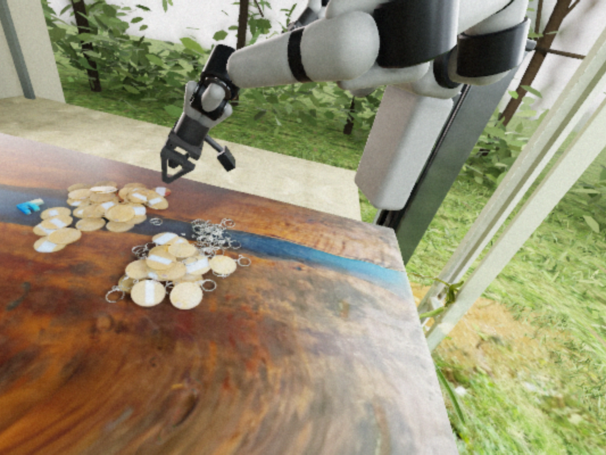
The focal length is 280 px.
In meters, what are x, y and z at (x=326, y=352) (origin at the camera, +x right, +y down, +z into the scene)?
(0.035, 0.193, 0.435)

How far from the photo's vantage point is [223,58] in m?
0.421

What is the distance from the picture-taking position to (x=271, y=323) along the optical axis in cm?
45.3

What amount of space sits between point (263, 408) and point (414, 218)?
26.15 inches

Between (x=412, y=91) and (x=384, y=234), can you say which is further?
(x=384, y=234)

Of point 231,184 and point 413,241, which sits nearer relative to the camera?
point 413,241

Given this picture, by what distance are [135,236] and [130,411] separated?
339 millimetres

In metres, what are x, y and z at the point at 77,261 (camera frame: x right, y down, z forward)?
(-0.398, 0.059, 0.464)

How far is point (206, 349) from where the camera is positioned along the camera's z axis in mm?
391

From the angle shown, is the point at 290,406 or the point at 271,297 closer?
the point at 290,406

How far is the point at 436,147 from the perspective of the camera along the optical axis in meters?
0.721

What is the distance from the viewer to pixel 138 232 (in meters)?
0.558

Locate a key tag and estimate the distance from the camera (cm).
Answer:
(146, 288), 43.9 cm

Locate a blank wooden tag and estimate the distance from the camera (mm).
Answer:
(65,239), 491 mm

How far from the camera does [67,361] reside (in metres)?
0.335

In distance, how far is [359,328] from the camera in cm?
48.8

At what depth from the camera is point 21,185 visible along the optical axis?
597 millimetres

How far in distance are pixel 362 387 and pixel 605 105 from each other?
120.0 cm

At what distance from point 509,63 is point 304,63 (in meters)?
0.362
